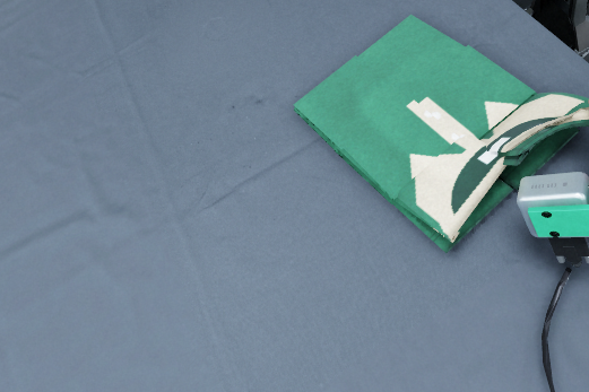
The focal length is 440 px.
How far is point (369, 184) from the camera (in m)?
0.437
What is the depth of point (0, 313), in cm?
46.7
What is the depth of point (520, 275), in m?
0.370
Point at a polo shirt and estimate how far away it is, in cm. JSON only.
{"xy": [449, 175], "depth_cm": 39.1}
